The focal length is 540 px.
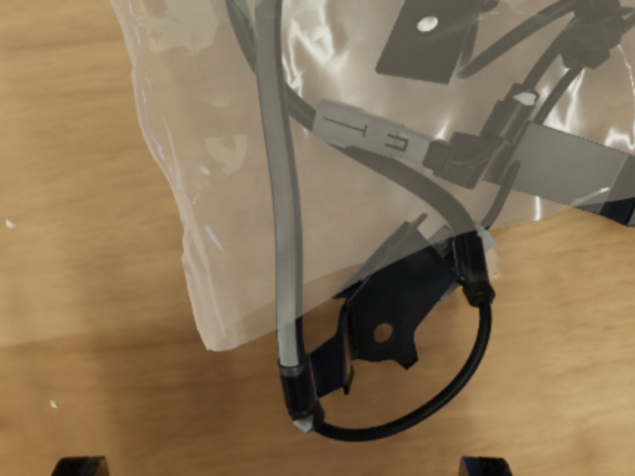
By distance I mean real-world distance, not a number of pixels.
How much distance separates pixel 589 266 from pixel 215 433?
0.556ft

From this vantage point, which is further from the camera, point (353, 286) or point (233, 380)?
point (233, 380)

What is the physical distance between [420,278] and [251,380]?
0.092 meters

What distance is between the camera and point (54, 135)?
0.208m

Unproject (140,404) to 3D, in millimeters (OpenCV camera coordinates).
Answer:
(-75, 69, 234)

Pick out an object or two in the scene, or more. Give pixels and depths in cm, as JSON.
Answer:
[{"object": "black cable assembly", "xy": [402, 289], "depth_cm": 17.9}]

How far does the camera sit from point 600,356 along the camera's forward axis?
0.229 metres

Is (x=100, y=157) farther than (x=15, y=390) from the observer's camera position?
No

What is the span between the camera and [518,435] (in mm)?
237

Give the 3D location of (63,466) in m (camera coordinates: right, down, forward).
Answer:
(-0.039, 0.034, 0.085)

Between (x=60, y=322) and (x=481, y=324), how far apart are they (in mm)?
166

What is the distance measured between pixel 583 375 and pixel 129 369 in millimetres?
189

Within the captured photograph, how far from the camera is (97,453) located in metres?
0.239

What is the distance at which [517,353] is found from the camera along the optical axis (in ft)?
0.750

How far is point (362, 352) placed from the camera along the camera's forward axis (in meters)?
0.181

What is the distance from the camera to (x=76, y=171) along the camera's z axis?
0.211 meters

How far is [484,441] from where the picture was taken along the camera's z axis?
9.36 inches

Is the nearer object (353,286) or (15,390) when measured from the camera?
(353,286)
